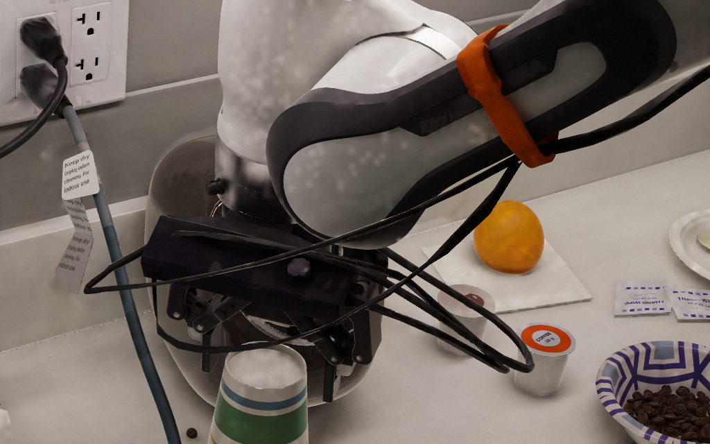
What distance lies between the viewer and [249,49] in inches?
43.48

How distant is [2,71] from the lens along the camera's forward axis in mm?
1354

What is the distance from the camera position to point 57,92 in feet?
4.265

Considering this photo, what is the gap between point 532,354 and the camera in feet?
4.838

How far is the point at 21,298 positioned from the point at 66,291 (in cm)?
4.0

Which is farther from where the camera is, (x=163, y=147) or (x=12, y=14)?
(x=163, y=147)

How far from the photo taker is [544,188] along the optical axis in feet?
5.831

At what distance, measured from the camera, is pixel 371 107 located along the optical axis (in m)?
1.003

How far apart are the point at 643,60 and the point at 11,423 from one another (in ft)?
2.173

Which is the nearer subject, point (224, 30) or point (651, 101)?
point (651, 101)

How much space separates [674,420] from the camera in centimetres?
147.8

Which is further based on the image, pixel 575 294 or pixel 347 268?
pixel 575 294

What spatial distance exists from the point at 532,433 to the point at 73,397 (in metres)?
0.369

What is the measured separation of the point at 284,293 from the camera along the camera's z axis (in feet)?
3.689

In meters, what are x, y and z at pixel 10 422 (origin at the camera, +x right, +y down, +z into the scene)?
(-0.267, 0.155, 1.393)

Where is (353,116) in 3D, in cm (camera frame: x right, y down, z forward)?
(-0.1, -5.9, 100.7)

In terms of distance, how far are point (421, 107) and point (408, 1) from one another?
0.465 feet
